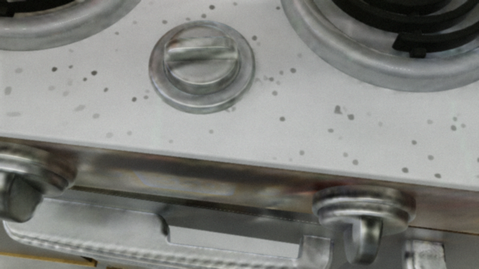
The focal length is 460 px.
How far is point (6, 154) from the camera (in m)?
0.238
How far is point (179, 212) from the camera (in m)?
0.323
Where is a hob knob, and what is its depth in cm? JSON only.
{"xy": [195, 53], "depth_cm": 21.3}
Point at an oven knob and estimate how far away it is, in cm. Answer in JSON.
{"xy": [363, 218], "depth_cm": 23.6}
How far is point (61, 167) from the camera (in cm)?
25.3
